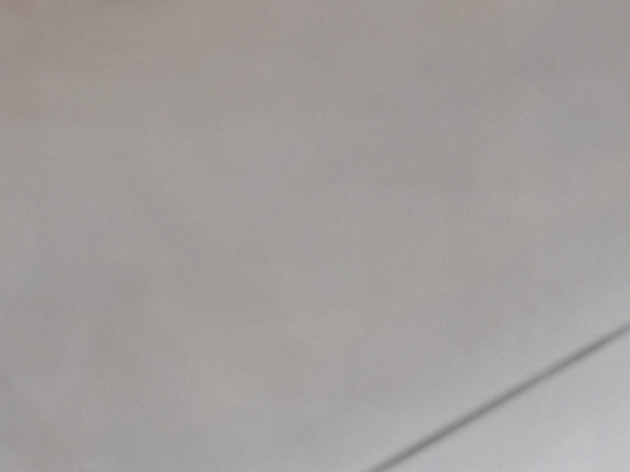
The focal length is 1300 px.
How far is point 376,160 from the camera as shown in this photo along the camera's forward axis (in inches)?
4.51

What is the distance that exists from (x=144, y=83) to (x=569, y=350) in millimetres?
44

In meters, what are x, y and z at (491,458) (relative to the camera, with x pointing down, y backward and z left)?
(0.019, -0.110, -0.015)

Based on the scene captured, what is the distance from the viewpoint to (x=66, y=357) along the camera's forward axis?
114mm

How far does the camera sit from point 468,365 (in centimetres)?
11.1

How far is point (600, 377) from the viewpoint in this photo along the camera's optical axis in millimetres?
110

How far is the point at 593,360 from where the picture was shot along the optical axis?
4.35 inches

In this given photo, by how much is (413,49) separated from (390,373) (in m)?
0.029

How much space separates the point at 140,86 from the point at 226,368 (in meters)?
0.026

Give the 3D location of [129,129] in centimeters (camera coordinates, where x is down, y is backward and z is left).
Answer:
(-1.0, -11.7, 1.6)

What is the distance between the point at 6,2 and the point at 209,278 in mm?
32

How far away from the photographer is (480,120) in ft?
0.375

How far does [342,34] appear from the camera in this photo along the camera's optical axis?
11.7cm

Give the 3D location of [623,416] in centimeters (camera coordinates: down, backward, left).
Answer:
(1.5, -11.0, -2.6)

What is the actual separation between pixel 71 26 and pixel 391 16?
1.14 inches

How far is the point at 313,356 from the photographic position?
113mm

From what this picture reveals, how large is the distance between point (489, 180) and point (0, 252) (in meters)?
0.043

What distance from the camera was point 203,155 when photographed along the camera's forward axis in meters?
0.116
